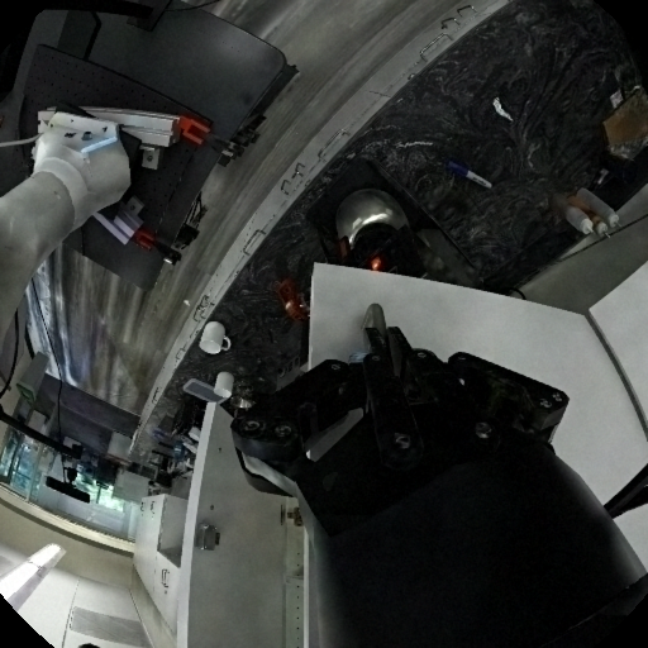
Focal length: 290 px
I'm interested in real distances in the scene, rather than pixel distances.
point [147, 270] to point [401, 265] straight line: 56.7 centimetres
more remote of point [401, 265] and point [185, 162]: point [185, 162]
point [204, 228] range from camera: 163.5 centimetres
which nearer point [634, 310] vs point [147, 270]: point [634, 310]
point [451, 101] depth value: 46.2 centimetres
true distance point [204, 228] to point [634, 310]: 191.3 centimetres
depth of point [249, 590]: 38.1 centimetres
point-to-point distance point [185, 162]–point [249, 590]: 79.7 centimetres
